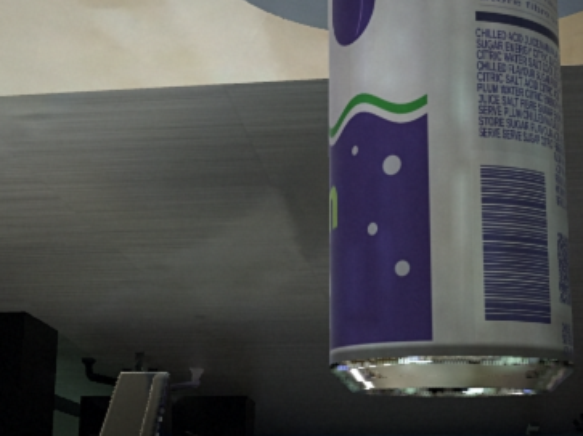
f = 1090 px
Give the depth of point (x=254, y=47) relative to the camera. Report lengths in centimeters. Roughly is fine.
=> Approximately 46 cm.
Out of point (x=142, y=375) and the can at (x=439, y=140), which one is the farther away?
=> The can at (x=439, y=140).
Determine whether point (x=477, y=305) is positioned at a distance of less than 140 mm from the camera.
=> No.
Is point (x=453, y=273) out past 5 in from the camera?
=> Yes.
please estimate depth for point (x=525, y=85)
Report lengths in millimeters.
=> Approximately 231 mm.
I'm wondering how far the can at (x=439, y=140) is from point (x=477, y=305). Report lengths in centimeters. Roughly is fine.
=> Approximately 3 cm.
